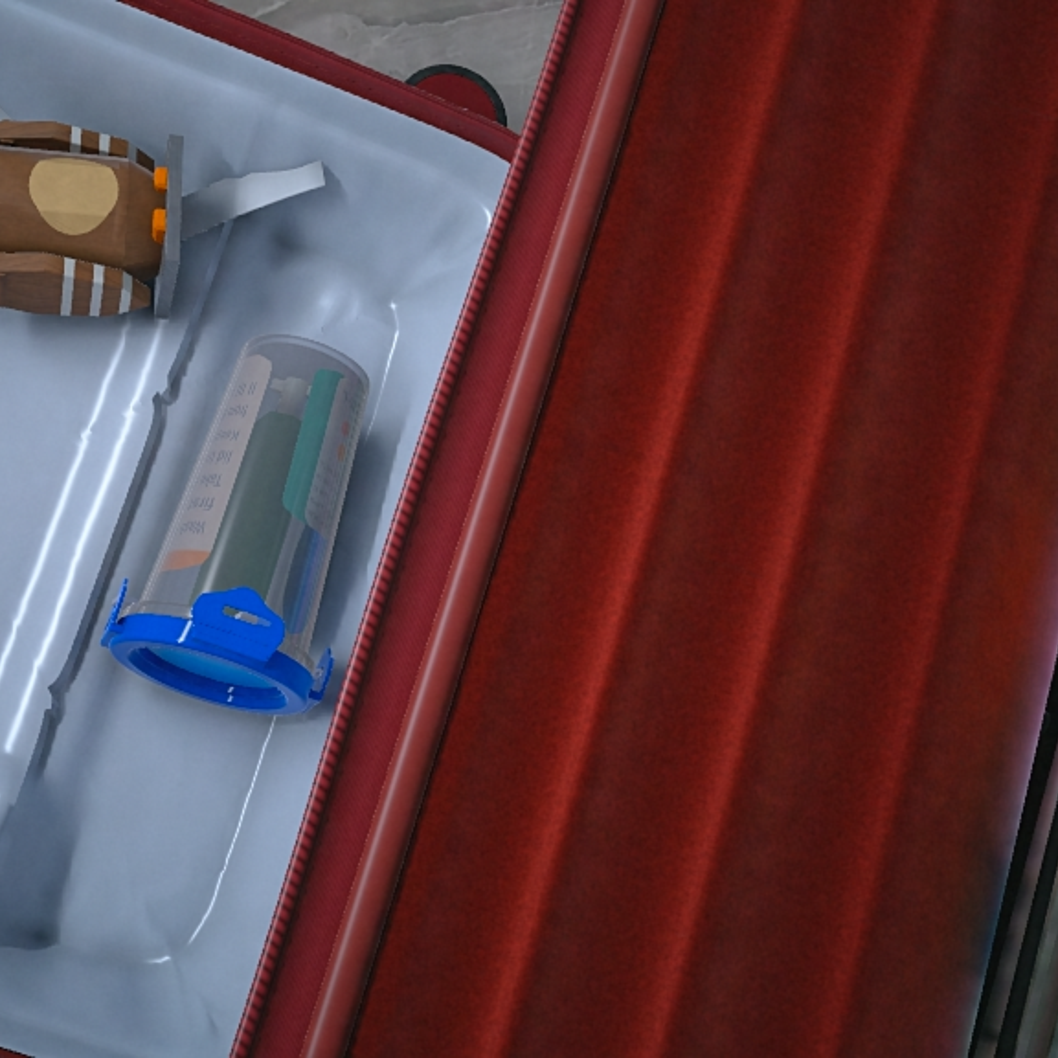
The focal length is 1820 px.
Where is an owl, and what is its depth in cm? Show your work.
Position in the image: (87, 254)
Opposite edges: (26, 311), (38, 121)
Apparent span = sqrt((38 - 26)^2 + (311 - 121)^2) = 190 px
True span ≈ 8.0 cm
Distance from the camera = focal length * true span / apparent span = 1820 * 8.0 / 190 = 76.6 cm
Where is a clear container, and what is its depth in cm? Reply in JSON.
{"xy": [280, 504], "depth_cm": 73.3}
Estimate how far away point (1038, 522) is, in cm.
31.8
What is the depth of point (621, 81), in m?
0.325
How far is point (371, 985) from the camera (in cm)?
29.1
